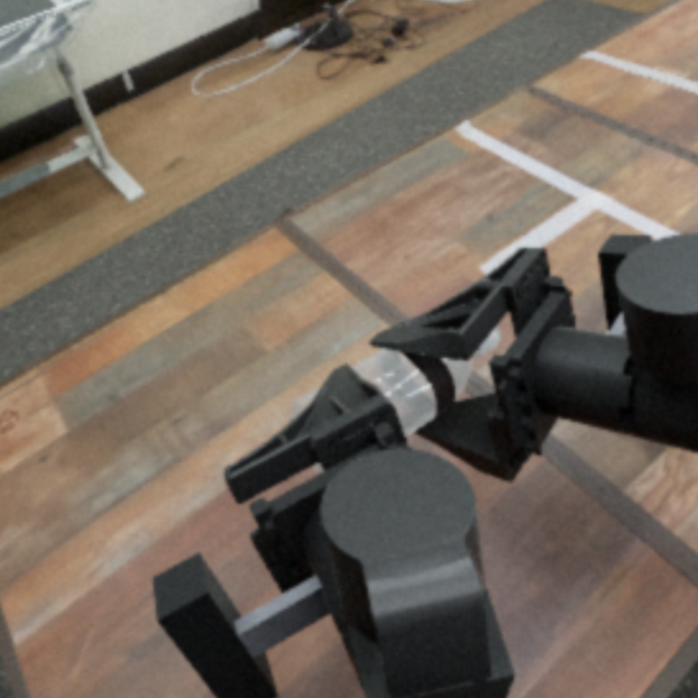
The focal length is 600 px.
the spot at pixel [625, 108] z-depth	85.5 cm.
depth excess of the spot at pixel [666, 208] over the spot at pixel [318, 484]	40.1 cm.
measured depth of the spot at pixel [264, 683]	32.0 cm.
